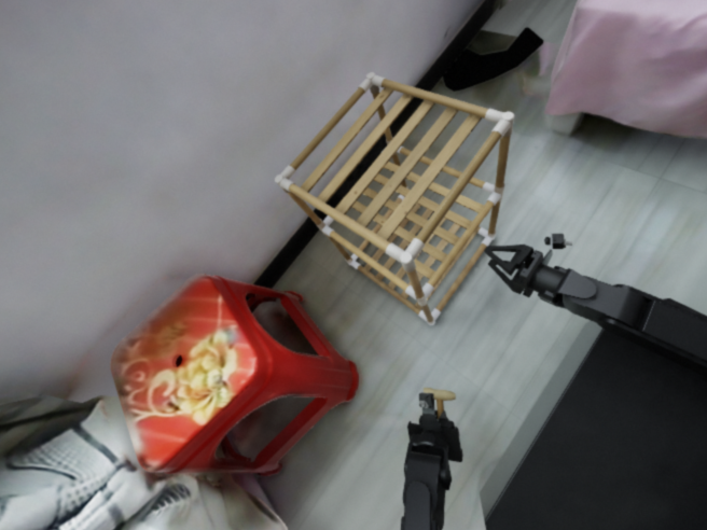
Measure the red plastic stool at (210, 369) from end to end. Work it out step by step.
Real size ≈ 50.8 cm
Endpoints: (155, 309), (286, 452)
Size in pixels = sqrt((286 - 155)^2 + (452 - 309)^2) = 194 px
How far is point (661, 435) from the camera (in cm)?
57.5
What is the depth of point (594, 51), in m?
0.86
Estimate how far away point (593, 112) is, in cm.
99.3
